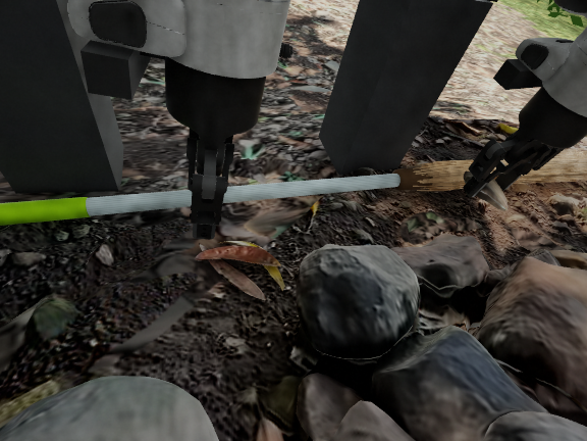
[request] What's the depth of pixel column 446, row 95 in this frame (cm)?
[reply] approximately 133.1 cm
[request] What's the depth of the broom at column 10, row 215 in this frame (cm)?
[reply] approximately 39.9 cm
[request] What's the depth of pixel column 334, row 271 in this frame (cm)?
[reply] approximately 31.5 cm
